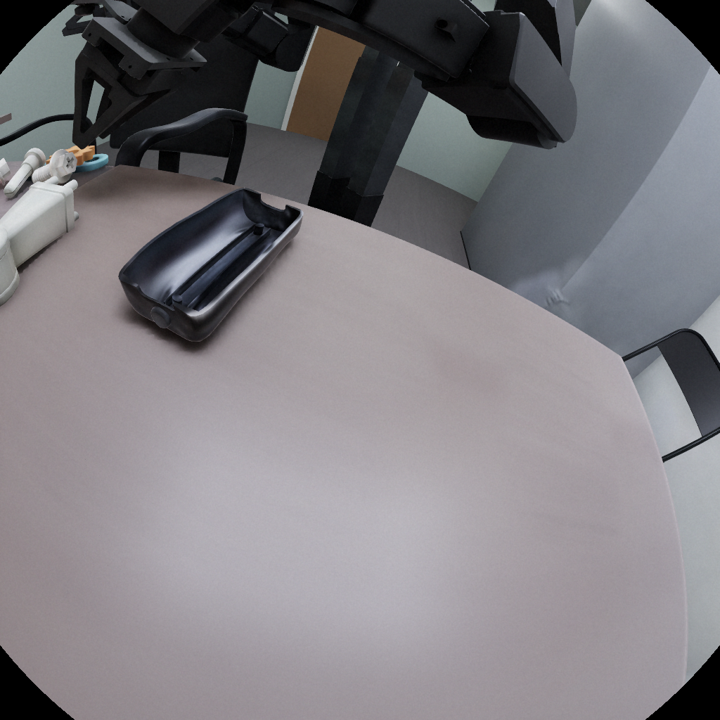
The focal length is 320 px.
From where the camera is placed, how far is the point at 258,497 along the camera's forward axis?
3.80 inches

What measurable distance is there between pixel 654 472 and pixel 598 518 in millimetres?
135

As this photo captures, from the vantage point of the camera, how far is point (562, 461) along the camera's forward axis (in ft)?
0.506

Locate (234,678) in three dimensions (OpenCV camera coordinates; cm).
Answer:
(-3.8, 9.6, 5.5)

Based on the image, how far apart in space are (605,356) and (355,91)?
0.639 meters

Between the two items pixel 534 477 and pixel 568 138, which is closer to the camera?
pixel 534 477

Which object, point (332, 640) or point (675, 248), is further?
point (675, 248)

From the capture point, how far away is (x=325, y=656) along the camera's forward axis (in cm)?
6.8

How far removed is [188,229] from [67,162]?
188 millimetres

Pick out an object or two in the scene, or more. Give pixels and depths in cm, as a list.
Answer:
- small black case [226,239]: 17.0 cm
- folding chair [694,363]: 68.2 cm

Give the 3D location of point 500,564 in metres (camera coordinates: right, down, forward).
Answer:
(0.059, 0.087, 0.105)

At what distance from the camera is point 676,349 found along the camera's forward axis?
2.492ft

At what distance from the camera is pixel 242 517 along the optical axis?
0.090m

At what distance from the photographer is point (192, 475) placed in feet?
0.303

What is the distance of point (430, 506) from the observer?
0.115 meters

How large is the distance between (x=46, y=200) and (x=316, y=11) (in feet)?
0.639

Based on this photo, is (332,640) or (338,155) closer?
(332,640)

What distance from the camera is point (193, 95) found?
537mm
